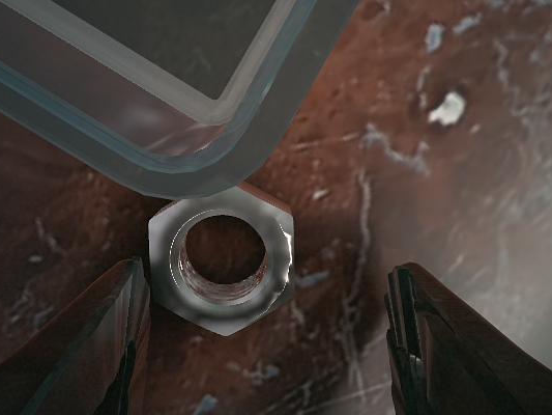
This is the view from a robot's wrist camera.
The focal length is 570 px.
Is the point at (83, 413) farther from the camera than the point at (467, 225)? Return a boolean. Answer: false
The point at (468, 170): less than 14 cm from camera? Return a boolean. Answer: true
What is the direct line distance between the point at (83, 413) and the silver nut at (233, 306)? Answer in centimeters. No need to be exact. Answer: 3
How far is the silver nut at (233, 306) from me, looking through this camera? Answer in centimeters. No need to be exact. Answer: 9
